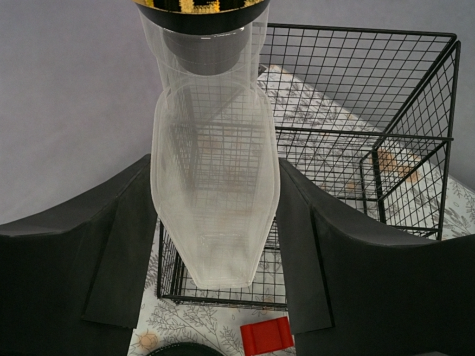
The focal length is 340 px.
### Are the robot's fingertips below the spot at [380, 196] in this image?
no

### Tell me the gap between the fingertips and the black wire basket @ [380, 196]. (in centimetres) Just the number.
35.9

